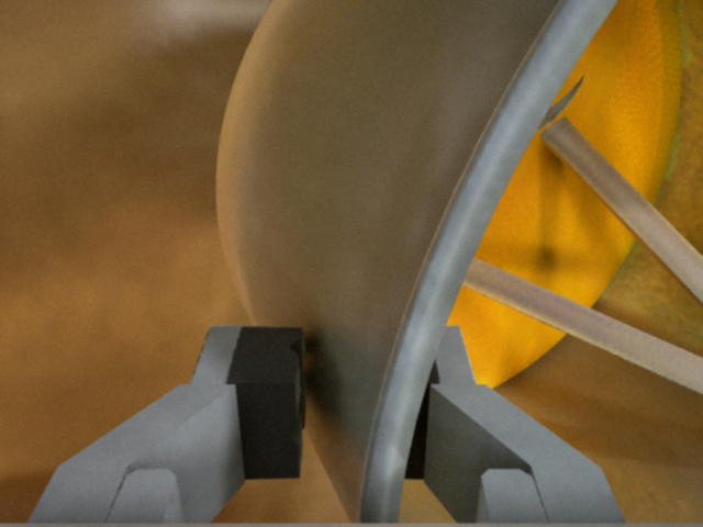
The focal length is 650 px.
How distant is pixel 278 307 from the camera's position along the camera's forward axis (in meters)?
0.121

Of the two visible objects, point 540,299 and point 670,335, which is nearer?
point 540,299

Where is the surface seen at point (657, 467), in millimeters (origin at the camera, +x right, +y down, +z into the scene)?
(93, 62, 198)

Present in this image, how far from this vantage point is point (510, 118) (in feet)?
0.199

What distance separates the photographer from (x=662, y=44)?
201mm

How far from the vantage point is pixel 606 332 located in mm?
178

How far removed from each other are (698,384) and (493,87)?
0.459 ft

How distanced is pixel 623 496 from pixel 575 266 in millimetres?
75

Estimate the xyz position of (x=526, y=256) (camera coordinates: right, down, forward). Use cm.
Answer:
(5.6, -0.2, 21.0)

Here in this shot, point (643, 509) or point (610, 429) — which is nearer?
point (643, 509)

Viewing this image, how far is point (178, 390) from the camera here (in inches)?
3.43

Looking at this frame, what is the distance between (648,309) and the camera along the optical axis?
0.226 metres

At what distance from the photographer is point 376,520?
2.98 inches

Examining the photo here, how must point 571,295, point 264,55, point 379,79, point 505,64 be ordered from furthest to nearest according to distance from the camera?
point 571,295 > point 264,55 > point 379,79 > point 505,64

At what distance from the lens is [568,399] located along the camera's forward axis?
22.1cm

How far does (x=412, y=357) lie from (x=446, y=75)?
0.036m

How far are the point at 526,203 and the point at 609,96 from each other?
4.1cm
